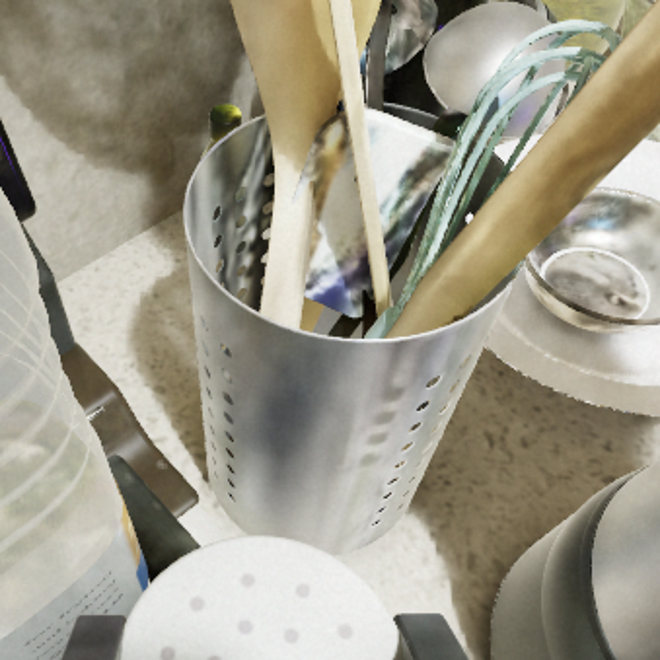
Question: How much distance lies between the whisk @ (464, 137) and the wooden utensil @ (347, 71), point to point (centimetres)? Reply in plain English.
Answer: They're about 4.6 cm apart.

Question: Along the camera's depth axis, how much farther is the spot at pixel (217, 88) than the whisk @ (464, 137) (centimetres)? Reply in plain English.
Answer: My estimate is 22.6 cm.

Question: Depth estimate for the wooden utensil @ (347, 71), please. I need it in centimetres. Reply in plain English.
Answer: That's 23.2 cm.

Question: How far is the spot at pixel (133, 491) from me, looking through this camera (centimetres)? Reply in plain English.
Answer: 31.8 cm or so.

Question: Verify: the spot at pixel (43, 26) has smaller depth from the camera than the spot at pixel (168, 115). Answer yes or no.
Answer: Yes.

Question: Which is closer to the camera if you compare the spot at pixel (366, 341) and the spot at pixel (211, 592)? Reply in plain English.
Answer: The spot at pixel (211, 592), by the look of it.

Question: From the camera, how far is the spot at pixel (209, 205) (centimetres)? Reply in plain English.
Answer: Around 28.6 cm.

